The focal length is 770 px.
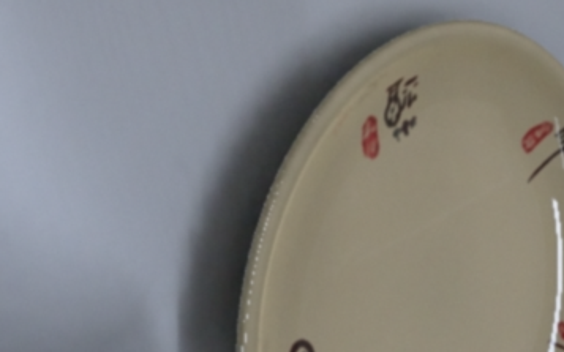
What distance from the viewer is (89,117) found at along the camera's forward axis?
0.15 m

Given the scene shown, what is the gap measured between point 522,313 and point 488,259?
25mm

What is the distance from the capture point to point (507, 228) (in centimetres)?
22.8

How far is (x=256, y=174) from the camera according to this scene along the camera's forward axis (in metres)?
0.18

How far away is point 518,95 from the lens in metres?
0.22

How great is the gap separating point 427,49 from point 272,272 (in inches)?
2.61

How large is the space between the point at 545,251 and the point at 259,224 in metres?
0.12

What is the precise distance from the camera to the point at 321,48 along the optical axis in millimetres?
188

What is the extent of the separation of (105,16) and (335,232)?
0.07 metres

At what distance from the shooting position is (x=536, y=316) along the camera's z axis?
24.0 centimetres

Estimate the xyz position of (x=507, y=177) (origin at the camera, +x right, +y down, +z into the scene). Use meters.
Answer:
(0.067, 0.001, 0.227)

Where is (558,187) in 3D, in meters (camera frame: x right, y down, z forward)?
(0.086, 0.003, 0.238)

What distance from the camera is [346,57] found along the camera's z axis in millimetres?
193

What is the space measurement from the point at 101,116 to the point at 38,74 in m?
0.01

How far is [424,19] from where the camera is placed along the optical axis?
20.9 centimetres

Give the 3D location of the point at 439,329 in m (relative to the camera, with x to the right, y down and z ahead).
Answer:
(0.044, 0.043, 0.212)

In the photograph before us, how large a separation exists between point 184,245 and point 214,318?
19mm

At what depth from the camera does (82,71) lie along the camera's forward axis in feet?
0.50
